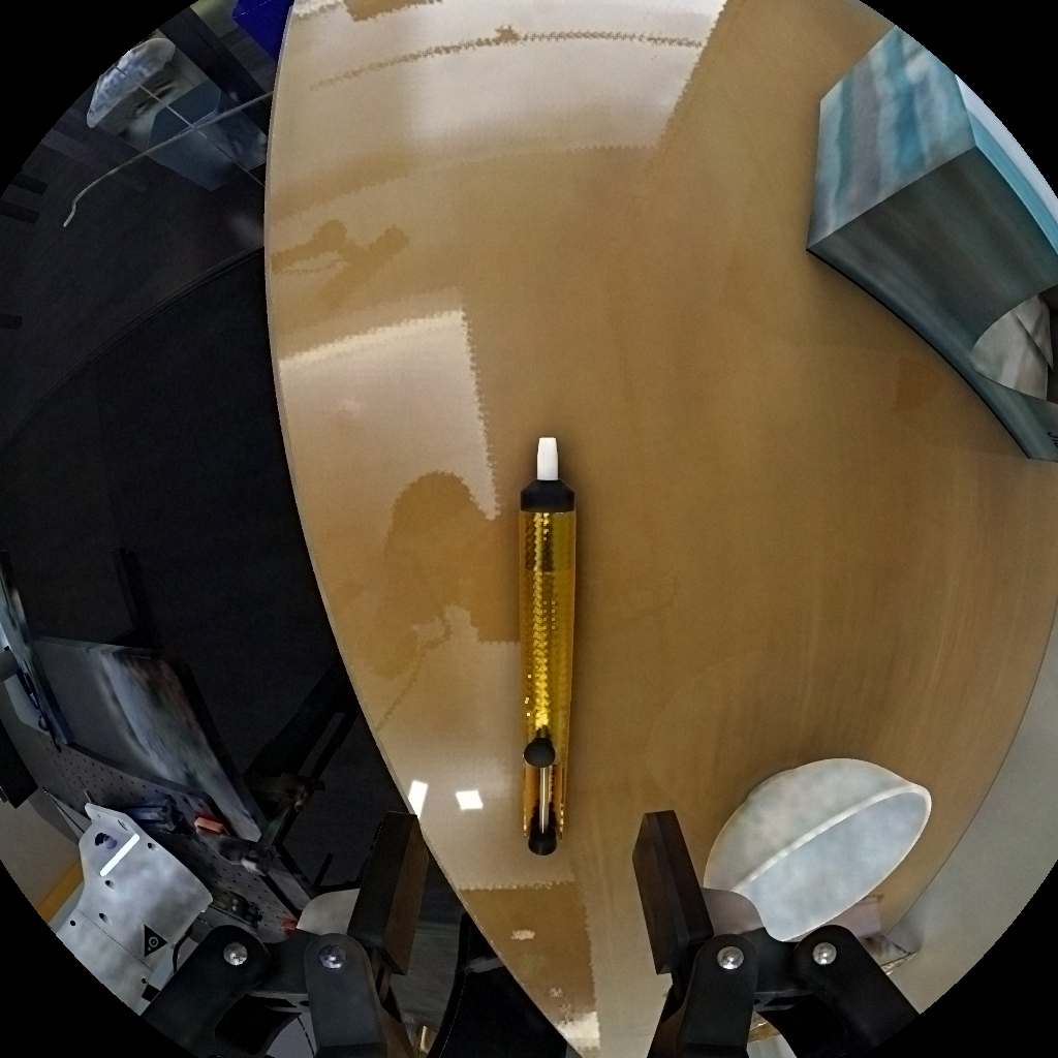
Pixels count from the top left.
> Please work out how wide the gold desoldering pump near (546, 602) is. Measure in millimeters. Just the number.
18
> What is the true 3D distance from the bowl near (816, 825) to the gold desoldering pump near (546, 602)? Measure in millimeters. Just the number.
138
